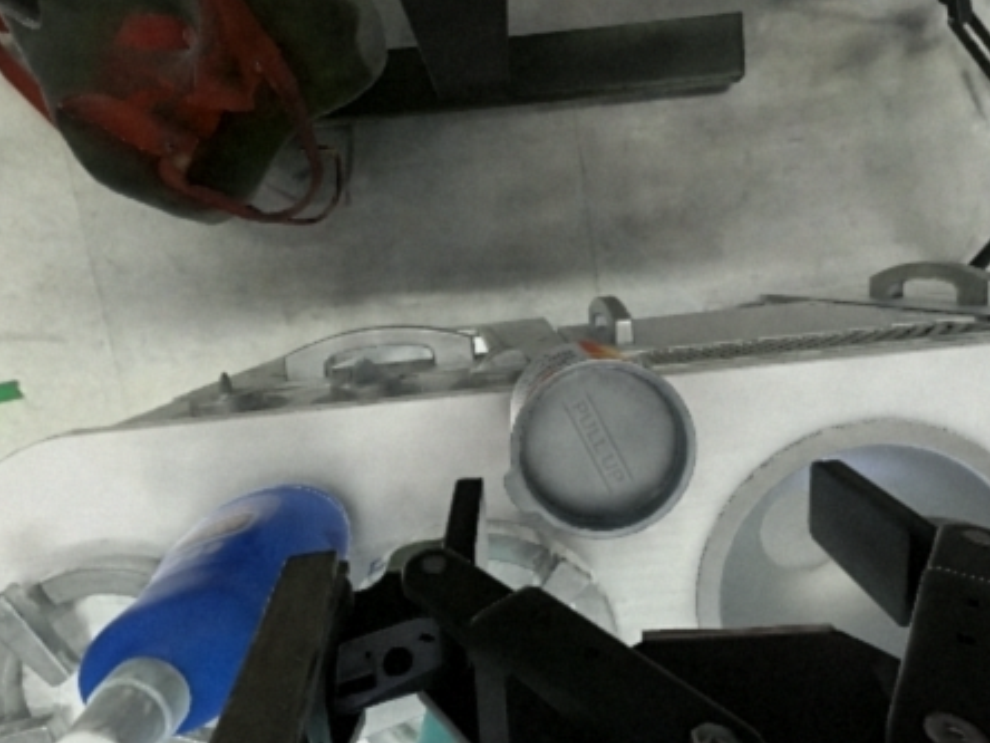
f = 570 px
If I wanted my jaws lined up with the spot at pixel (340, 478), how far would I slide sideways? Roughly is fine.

left: 11 cm

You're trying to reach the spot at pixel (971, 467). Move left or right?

right

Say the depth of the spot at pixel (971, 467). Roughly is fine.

26 cm

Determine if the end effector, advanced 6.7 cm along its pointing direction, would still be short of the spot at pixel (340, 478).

yes

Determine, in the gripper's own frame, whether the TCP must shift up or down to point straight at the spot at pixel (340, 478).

down

